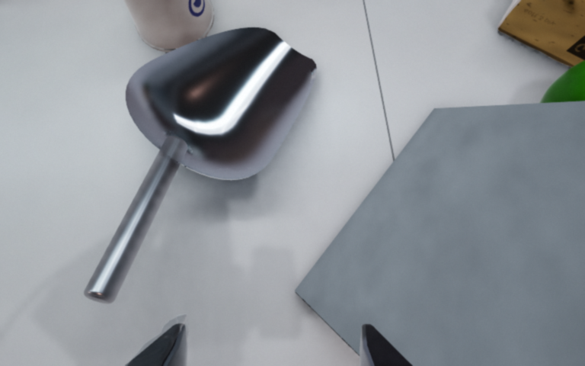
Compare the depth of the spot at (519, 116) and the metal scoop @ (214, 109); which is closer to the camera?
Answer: spot at (519, 116)
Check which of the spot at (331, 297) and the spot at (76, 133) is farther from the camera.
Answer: spot at (76, 133)
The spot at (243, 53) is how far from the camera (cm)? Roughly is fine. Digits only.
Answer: 31
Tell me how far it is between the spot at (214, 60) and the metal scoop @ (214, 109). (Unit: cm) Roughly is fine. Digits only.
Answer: 4
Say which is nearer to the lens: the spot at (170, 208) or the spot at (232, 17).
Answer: spot at (170, 208)
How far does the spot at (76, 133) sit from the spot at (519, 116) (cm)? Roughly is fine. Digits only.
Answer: 35
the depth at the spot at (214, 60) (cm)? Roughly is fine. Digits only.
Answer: 30
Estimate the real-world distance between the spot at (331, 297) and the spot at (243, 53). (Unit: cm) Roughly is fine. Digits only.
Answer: 22
